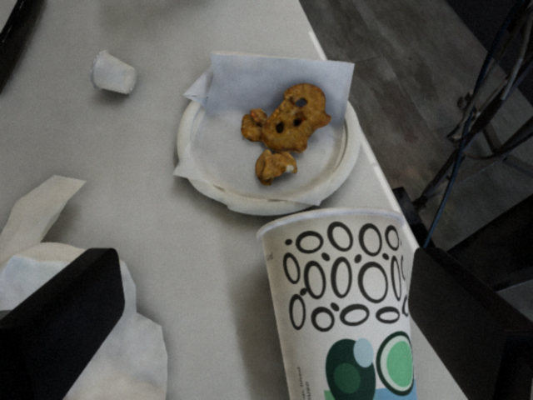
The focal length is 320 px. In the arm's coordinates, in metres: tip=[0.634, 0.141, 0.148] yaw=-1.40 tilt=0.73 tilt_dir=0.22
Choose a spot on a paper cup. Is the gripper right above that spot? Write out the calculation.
Paper cup: at (358, 262)
Where the gripper would land: (272, 309)
Gap right in the picture ~ 0.043 m
Gap up in the picture ~ 0.011 m
Picture right, in the arm's axes = (cos(yaw), sin(yaw)) = (cos(-1.40), sin(-1.40)) = (0.170, -0.985)
Picture up, in the arm's axes = (-sin(yaw), cos(yaw)) = (0.985, 0.170)
Move = gap right * picture right + gap up * picture up = 0.043 * (0.170, -0.985) + 0.011 * (0.985, 0.170) = (0.018, -0.040) m
Goal = tip + move = (0.634, 0.141) + (0.018, -0.040) = (0.652, 0.101) m
Distance to move = sqrt(0.018**2 + (-0.040)**2) = 0.044 m
Lined up (within 0.02 m)? 0.044 >= 0.02, so no
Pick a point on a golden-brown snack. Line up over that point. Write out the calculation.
Golden-brown snack: at (315, 116)
Where the gripper would land: (272, 309)
Gap right in the picture ~ 0.036 m
Gap up in the picture ~ 0.145 m
Picture right, in the arm's axes = (cos(yaw), sin(yaw)) = (cos(-1.40), sin(-1.40)) = (0.170, -0.985)
Picture up, in the arm's axes = (-sin(yaw), cos(yaw)) = (0.985, 0.170)
Move = gap right * picture right + gap up * picture up = 0.036 * (0.170, -0.985) + 0.145 * (0.985, 0.170) = (0.149, -0.011) m
Goal = tip + move = (0.634, 0.141) + (0.149, -0.011) = (0.783, 0.130) m
Distance to move = sqrt(0.149**2 + (-0.011)**2) = 0.149 m
Lined up to begin with (within 0.02 m)? 0.149 >= 0.02, so no
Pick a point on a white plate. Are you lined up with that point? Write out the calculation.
White plate: at (252, 202)
Where the gripper would land: (272, 309)
Gap right in the picture ~ -0.014 m
Gap up in the picture ~ 0.073 m
Picture right, in the arm's axes = (cos(yaw), sin(yaw)) = (cos(-1.40), sin(-1.40)) = (0.170, -0.985)
Picture up, in the arm's axes = (-sin(yaw), cos(yaw)) = (0.985, 0.170)
Move = gap right * picture right + gap up * picture up = -0.014 * (0.170, -0.985) + 0.073 * (0.985, 0.170) = (0.070, 0.026) m
Goal = tip + move = (0.634, 0.141) + (0.070, 0.026) = (0.704, 0.167) m
Distance to move = sqrt(0.070**2 + 0.026**2) = 0.075 m
Lined up (within 0.02 m)? 0.075 >= 0.02, so no
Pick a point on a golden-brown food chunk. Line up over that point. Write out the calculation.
Golden-brown food chunk: at (261, 165)
Where the gripper would land: (272, 309)
Gap right in the picture ~ -0.009 m
Gap up in the picture ~ 0.109 m
Picture right, in the arm's axes = (cos(yaw), sin(yaw)) = (cos(-1.40), sin(-1.40)) = (0.170, -0.985)
Picture up, in the arm's axes = (-sin(yaw), cos(yaw)) = (0.985, 0.170)
Move = gap right * picture right + gap up * picture up = -0.009 * (0.170, -0.985) + 0.109 * (0.985, 0.170) = (0.106, 0.027) m
Goal = tip + move = (0.634, 0.141) + (0.106, 0.027) = (0.740, 0.168) m
Distance to move = sqrt(0.106**2 + 0.027**2) = 0.109 m
Lined up to begin with (within 0.02 m)? 0.109 >= 0.02, so no
